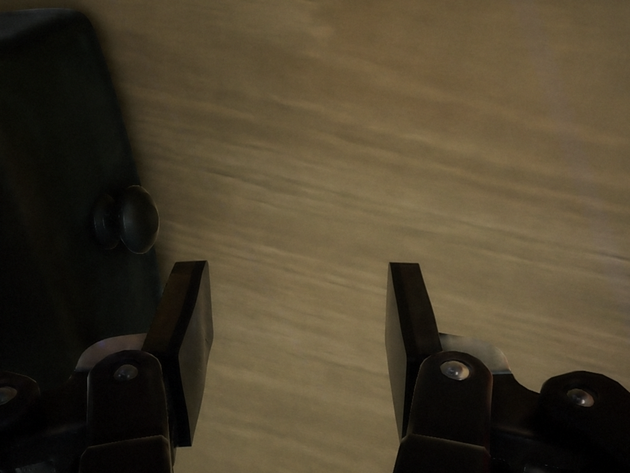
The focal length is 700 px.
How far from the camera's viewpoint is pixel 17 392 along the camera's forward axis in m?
0.11

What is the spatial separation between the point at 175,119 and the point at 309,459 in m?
0.17

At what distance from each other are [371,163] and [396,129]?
0.63 inches

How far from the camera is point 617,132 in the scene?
222 mm

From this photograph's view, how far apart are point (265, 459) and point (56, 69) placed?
200mm

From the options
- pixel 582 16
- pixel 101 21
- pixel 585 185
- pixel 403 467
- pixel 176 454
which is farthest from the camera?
pixel 176 454

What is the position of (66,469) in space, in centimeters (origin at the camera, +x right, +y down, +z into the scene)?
(-4.0, 3.7, 11.3)

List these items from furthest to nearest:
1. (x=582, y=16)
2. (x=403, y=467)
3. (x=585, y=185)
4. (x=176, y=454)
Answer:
(x=176, y=454) > (x=585, y=185) > (x=582, y=16) > (x=403, y=467)

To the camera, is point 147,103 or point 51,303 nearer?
point 51,303

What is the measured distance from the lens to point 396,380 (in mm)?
137

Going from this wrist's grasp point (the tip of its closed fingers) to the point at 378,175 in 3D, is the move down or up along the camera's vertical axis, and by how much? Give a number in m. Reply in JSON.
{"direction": "up", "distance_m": 0.035}

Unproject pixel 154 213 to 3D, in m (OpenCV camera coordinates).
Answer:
(-0.056, -0.008, 0.247)

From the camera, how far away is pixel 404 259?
26.4 centimetres

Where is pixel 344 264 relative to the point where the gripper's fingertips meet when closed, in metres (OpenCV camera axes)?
(0.015, -0.002, 0.110)

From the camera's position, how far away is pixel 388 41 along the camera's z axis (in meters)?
0.23

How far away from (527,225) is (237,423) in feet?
0.54

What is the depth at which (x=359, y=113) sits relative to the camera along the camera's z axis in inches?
9.55

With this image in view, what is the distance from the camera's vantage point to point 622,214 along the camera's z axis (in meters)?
0.23

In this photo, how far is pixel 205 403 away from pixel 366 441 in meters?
0.08

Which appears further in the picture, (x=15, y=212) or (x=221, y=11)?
(x=221, y=11)

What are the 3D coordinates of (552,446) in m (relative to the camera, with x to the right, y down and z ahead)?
(0.036, 0.032, 0.108)

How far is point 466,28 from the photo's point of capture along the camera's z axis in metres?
0.22

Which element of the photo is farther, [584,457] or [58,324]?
[58,324]

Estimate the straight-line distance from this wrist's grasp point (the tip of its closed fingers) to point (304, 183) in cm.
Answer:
10.4

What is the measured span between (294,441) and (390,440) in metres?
0.05

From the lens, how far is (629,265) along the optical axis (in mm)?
241

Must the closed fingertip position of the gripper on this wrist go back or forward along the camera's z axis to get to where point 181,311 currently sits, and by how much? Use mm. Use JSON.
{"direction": "back", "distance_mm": 26}
